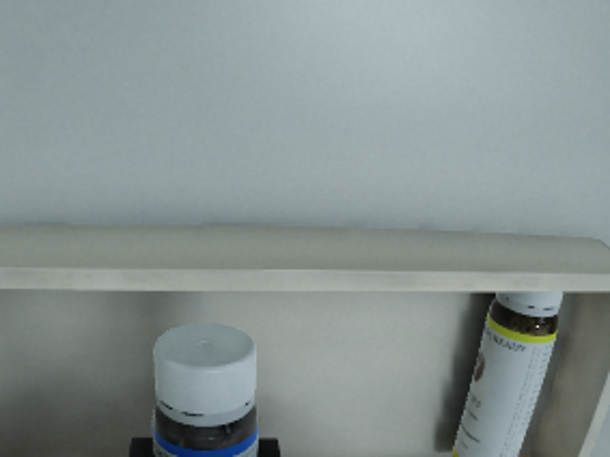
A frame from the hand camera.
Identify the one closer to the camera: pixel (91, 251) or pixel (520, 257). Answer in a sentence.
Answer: Pixel (91, 251) is nearer the lens.
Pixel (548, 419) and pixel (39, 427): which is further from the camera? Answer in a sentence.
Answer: Pixel (548, 419) is the more distant one.
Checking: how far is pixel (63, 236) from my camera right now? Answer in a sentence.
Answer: The camera is 146 mm from pixel (63, 236).
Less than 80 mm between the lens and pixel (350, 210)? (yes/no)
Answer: No
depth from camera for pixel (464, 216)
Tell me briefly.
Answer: Maybe 174 mm.
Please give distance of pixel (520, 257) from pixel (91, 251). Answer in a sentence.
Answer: I'd say 122 mm.
